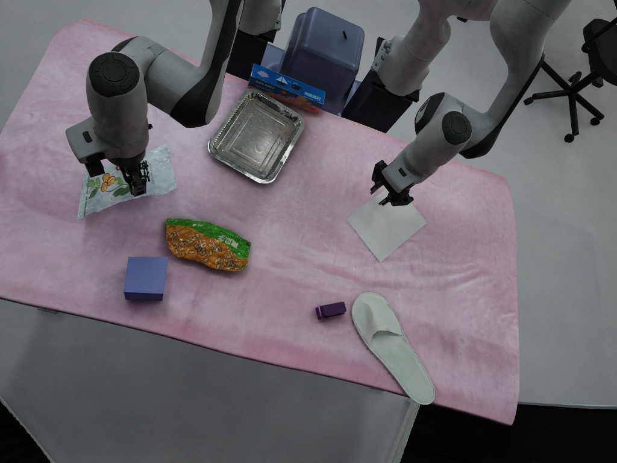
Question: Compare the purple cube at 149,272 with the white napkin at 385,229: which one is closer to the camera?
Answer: The purple cube is nearer the lens.

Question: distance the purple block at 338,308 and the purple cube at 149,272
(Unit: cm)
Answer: Estimated: 42.9 centimetres.

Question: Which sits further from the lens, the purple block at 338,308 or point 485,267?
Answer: The more distant is point 485,267.

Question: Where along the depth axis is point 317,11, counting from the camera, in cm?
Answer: That's 132.2 centimetres.

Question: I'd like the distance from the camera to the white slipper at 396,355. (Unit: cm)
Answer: Around 102.5 centimetres.

